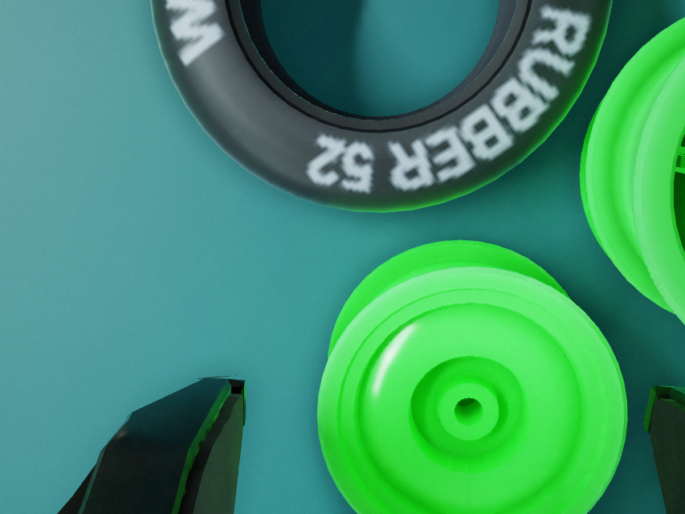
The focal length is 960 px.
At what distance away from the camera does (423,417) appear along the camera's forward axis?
0.367 ft

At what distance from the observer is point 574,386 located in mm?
108

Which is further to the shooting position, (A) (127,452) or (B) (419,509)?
(B) (419,509)

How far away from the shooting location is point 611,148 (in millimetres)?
99

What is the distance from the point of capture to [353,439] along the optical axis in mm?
108

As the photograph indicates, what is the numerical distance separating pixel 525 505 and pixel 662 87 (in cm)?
5.2

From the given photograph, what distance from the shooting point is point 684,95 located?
0.079 meters

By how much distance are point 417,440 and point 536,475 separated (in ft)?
0.045

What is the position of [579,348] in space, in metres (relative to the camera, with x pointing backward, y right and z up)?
(-0.105, 0.026, -0.010)

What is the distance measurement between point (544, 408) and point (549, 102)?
3.4 centimetres

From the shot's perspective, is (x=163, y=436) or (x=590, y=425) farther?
(x=590, y=425)

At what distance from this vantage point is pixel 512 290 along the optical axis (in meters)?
0.104

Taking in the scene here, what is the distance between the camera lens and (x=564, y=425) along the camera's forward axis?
0.108 meters

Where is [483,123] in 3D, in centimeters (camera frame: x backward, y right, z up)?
(-10.0, 1.5, 1.4)

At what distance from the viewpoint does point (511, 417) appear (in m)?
0.111

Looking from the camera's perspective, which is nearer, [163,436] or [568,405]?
[163,436]

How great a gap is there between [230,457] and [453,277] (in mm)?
30
